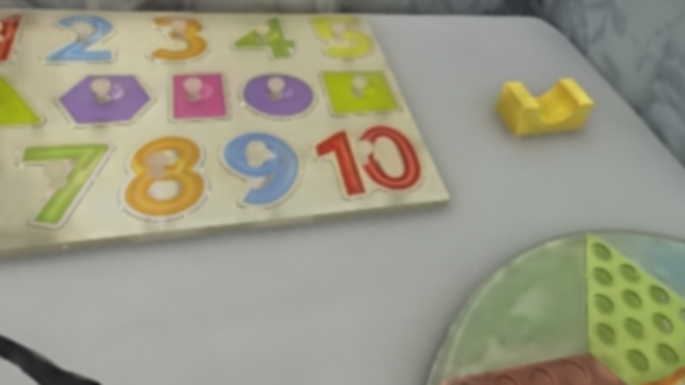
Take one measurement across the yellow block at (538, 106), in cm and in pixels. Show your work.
Real size: about 7.1 cm
Edges: (495, 109), (592, 104)
Apparent size = sqrt((592 - 495)^2 + (109 - 104)^2) = 97 px
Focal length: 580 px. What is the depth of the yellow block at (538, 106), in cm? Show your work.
Depth = focal length * real size / apparent size = 580 * 7.1 / 97 = 42.5 cm
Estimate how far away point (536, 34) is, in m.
0.558
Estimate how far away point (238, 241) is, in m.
0.306
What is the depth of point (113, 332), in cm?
25.6
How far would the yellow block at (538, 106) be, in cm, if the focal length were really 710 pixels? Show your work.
Depth = focal length * real size / apparent size = 710 * 7.1 / 97 = 52.0 cm
